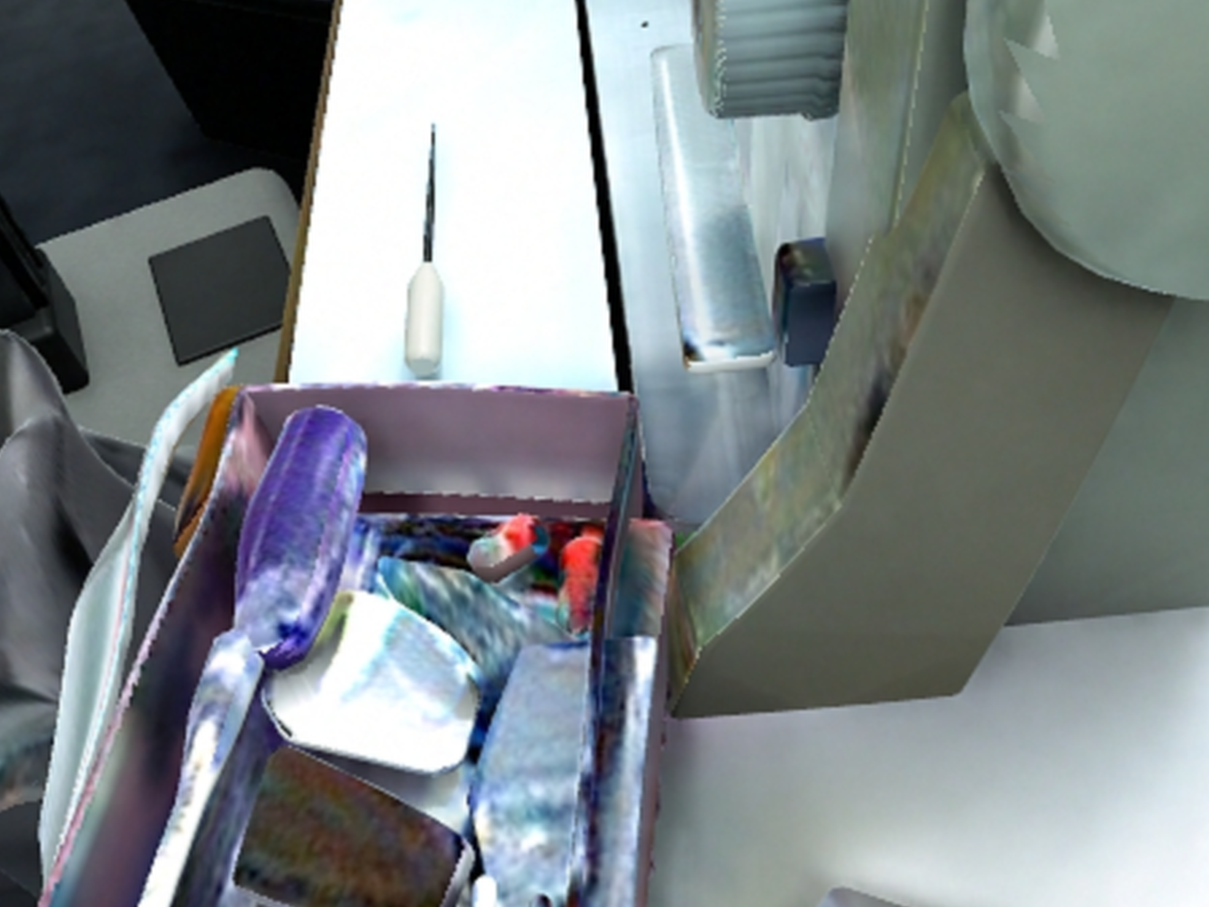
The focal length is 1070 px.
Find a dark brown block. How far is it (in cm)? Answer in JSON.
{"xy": [333, 878], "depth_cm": 18.8}
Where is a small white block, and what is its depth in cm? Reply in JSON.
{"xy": [362, 681], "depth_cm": 22.3}
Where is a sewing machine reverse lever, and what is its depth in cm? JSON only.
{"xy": [711, 317], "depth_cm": 21.6}
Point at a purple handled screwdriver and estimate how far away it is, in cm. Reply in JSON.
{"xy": [276, 627], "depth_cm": 21.8}
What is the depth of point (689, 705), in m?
0.246
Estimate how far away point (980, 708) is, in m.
0.244
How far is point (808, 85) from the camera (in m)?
0.189
